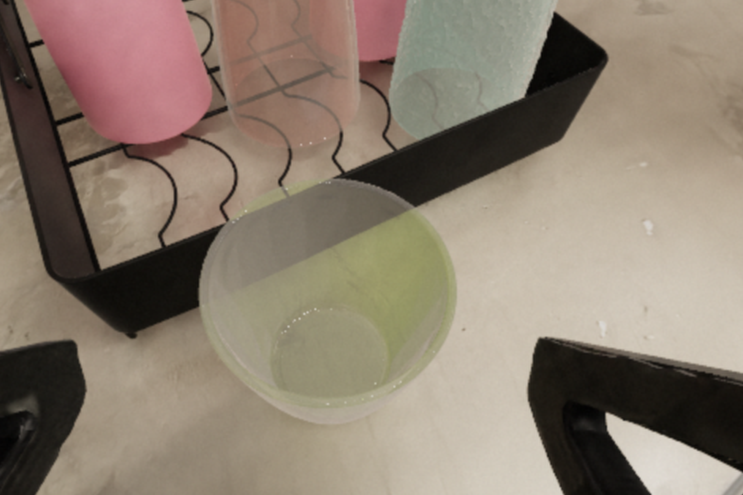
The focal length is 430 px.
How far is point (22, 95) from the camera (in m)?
0.230
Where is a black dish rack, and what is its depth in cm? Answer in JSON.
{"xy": [146, 275], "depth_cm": 16.9}
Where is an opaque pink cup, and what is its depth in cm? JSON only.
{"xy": [135, 43], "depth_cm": 21.0}
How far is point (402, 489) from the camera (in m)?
0.193
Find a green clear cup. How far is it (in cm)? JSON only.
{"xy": [296, 282], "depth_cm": 20.5}
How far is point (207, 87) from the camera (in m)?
0.267
